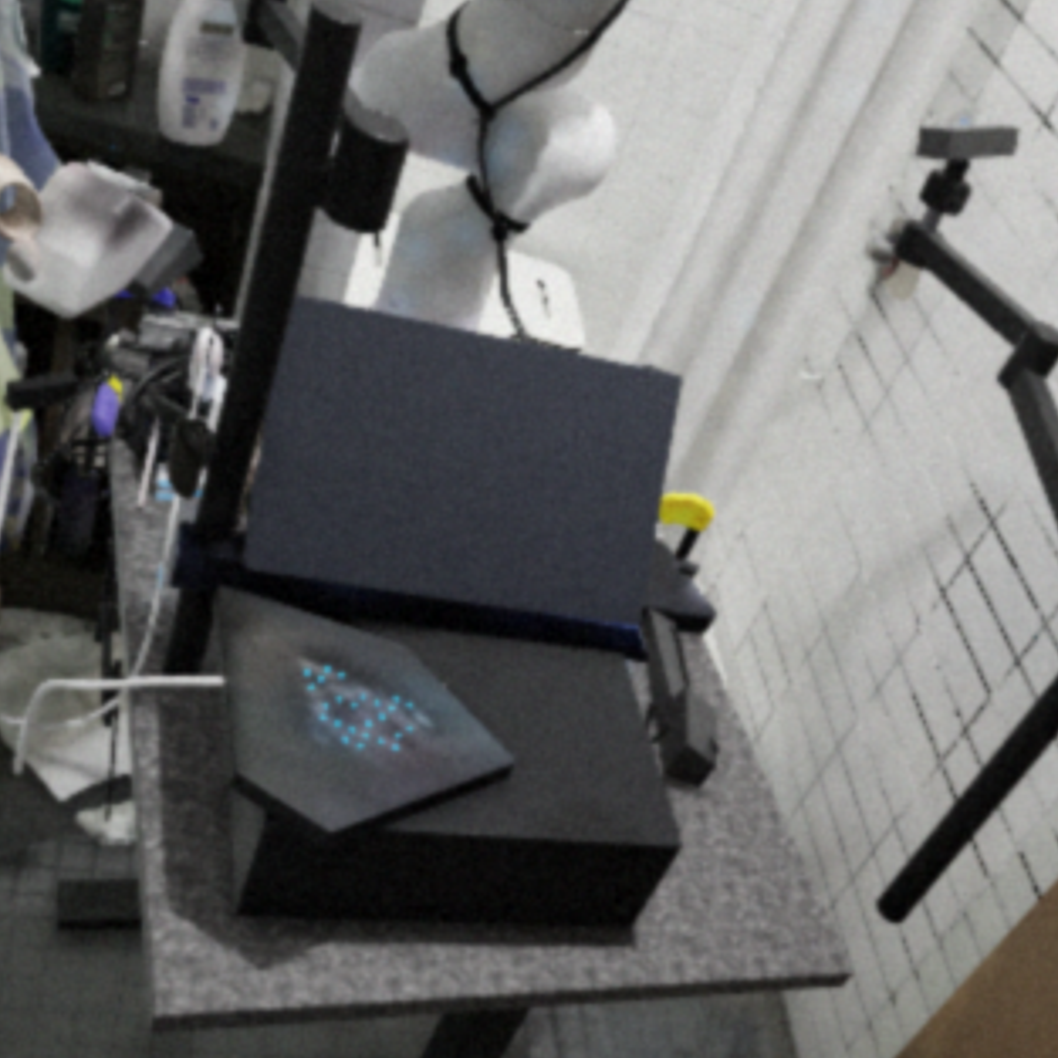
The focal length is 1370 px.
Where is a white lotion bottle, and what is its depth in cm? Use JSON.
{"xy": [194, 109], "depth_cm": 180.7}
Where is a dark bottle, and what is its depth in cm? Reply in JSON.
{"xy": [109, 18], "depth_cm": 173.6}
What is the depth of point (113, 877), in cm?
207.9
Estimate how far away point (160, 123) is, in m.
1.81
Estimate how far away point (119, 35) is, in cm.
176.8
